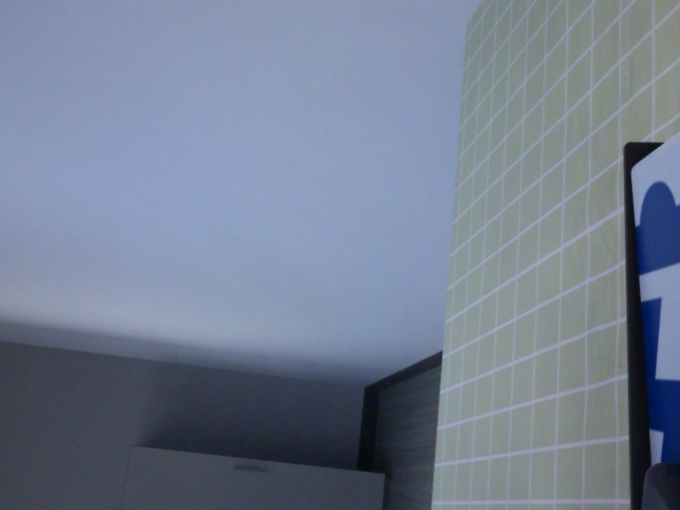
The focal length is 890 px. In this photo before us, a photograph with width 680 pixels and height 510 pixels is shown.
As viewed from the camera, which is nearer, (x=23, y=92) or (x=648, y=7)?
(x=648, y=7)

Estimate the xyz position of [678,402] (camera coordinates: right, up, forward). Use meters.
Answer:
(0.044, -0.019, 0.116)

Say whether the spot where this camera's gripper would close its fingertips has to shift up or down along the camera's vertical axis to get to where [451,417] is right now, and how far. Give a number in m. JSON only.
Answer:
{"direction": "down", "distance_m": 0.134}

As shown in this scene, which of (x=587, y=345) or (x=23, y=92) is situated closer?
(x=587, y=345)

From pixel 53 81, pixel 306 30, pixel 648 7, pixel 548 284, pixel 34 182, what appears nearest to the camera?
pixel 648 7

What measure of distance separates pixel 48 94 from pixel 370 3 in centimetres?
62.7

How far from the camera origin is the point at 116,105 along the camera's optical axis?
57.53 inches

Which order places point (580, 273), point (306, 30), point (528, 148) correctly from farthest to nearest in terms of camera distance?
point (306, 30) → point (528, 148) → point (580, 273)

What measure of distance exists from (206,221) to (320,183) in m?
0.429

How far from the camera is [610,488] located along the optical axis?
0.576 metres

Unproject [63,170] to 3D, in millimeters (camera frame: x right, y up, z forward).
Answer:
(-558, 171, 1802)

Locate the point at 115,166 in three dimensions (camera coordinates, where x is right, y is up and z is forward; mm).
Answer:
(-441, 173, 1751)

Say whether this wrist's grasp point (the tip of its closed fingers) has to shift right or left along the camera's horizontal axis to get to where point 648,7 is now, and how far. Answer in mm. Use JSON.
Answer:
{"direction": "right", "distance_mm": 169}

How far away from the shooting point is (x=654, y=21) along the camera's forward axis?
0.612 m

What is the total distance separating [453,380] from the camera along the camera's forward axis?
939 millimetres

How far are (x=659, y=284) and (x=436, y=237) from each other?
1.871 meters

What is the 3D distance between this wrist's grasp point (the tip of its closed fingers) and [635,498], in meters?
0.012

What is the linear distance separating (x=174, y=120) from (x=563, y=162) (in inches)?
35.59

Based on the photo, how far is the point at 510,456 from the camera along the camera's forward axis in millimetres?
752

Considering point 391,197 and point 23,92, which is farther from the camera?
point 391,197

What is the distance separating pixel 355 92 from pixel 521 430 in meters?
0.714

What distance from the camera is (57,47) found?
50.49 inches

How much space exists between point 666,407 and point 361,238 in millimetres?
1931

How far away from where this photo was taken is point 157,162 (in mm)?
1705

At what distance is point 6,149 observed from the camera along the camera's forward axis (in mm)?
1719

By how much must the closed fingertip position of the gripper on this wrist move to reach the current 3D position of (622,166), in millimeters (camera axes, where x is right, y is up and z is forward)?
(152, 97, 511)

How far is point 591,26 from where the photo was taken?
718 millimetres
